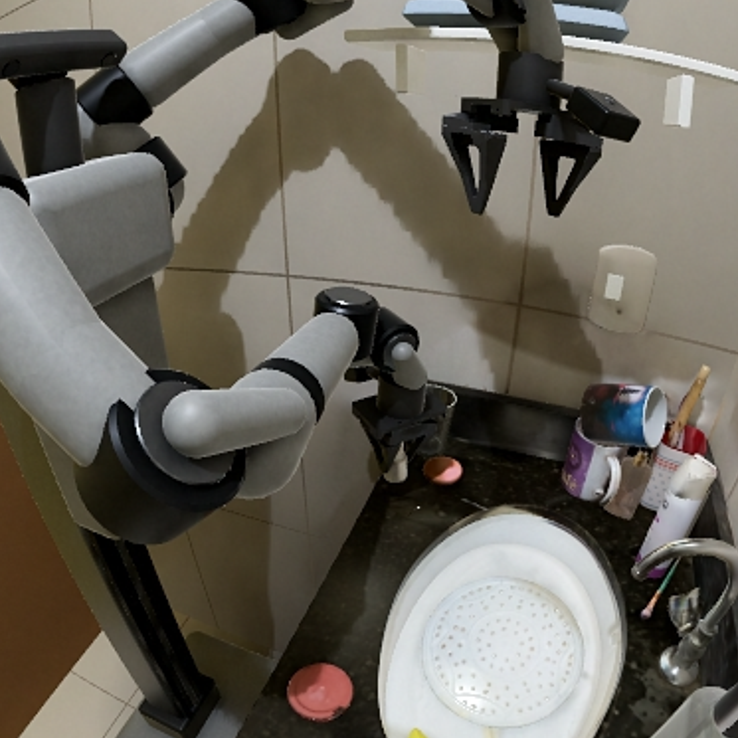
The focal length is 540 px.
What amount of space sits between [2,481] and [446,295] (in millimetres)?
1069

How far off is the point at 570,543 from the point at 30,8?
129.7 centimetres

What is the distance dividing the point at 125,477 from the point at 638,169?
2.109 ft

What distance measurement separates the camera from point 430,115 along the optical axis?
0.641m

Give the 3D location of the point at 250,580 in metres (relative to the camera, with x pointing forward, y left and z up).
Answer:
(1.252, 0.300, -0.530)

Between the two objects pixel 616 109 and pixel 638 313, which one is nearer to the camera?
pixel 616 109

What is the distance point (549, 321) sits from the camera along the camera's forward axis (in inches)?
28.09

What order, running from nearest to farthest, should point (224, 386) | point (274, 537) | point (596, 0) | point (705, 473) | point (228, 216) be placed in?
point (596, 0), point (705, 473), point (228, 216), point (224, 386), point (274, 537)

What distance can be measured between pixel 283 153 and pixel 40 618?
131.0 centimetres

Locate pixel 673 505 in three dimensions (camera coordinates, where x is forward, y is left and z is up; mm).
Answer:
(520, -344, -142)

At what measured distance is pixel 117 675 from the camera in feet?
4.157

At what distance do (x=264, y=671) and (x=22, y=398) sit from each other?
45.11 inches

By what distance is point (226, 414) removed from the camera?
10.52 inches

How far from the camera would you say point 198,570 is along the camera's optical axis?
1.319 m

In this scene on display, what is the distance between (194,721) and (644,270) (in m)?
1.203

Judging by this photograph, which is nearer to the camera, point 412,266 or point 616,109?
point 616,109

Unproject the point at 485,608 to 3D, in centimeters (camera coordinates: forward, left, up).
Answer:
(56.8, -13.9, -27.4)

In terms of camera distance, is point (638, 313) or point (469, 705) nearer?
point (469, 705)

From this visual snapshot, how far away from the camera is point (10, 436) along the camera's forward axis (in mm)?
597

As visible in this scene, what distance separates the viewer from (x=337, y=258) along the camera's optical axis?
78.0 cm

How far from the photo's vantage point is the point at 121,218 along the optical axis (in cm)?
45.2

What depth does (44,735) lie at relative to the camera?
3.448ft

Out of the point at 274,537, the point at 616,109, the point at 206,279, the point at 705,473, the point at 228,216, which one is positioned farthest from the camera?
the point at 274,537
